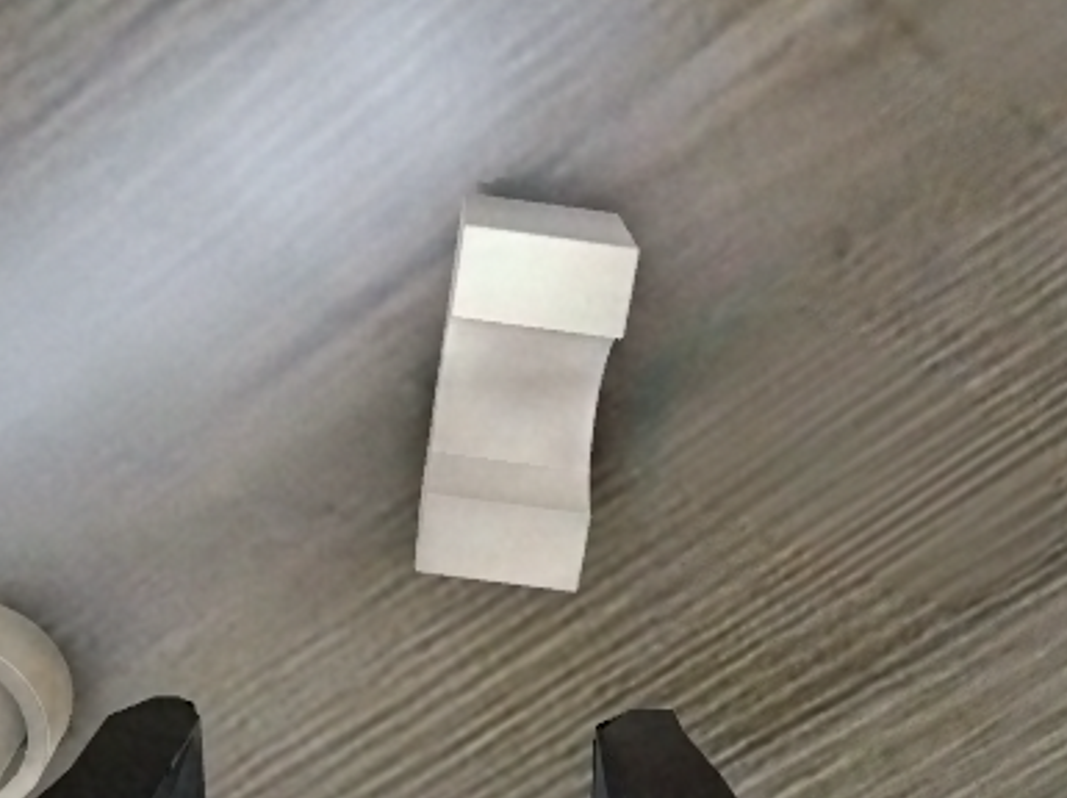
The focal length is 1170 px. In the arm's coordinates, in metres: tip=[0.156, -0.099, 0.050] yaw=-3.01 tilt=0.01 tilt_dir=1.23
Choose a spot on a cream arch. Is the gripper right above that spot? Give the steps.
Cream arch: pixel (566, 295)
Where the gripper would land: (420, 539)
Gap right in the picture ≈ 0.025 m
Gap up in the picture ≈ 0.056 m
Picture right, in the arm's axes = (cos(yaw), sin(yaw)) = (cos(-3.01), sin(-3.01)) = (-0.991, -0.131)
Picture up, in the arm's axes = (-sin(yaw), cos(yaw)) = (0.131, -0.991)
Move = gap right × picture right + gap up × picture up = 0.025 × (-0.991, -0.131) + 0.056 × (0.131, -0.991) = (-0.017, -0.059) m
Goal = tip + move = (0.156, -0.099) + (-0.017, -0.059) = (0.139, -0.158) m
Distance to move = √((-0.017)² + (-0.059)²) = 0.061 m
Lined up (within 0.02 m)? 0.061 ≥ 0.02, so no
